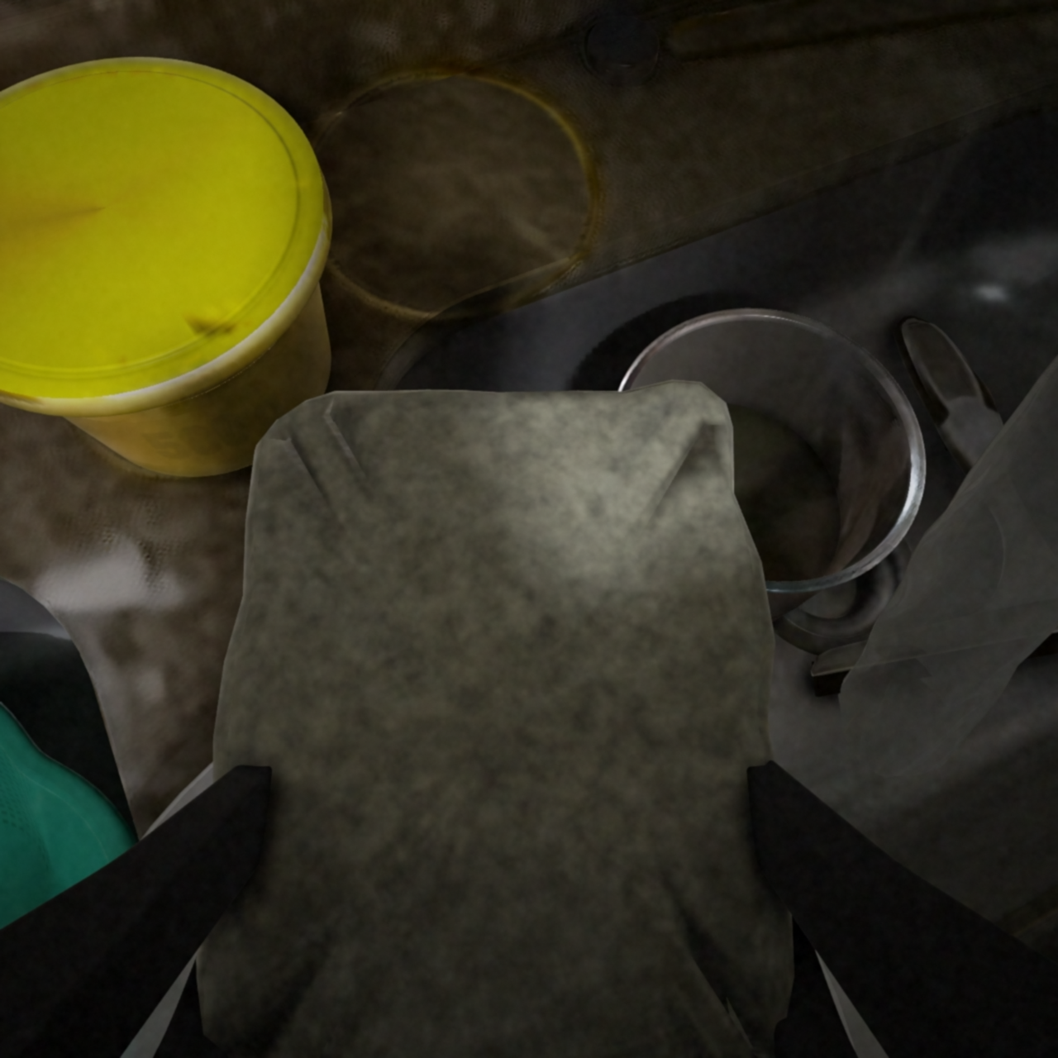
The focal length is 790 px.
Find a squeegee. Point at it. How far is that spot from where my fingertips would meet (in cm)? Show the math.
Where the fingertips would meet: pixel (511, 769), depth ≈ 10.9 cm
Squeegee: pixel (958, 430), depth ≈ 40.5 cm
Forward = object depth − fingertip depth = 40.5 − 10.9 = 29.6 cm
Right of the fingertips ≈ 22.4 cm
Down from the fingertips ≈ -8.4 cm
Total distance = √(forward² + right² + down²) = √(29.6² + 22.4² + (-8.4)²) = 38.1 cm
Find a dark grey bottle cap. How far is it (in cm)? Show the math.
Location: (614, 58)
Edges: (587, 44), (657, 53)
Size in the image = √((657 − 587)² + (53 − 44)²) = 71 px
Real size ≈ 3.0 cm
Depth = focal length × real size / size in the image = 790 × 3.0 / 71 = 33.4 cm
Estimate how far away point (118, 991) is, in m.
0.061
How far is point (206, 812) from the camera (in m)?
0.081
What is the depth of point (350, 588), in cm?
10.1
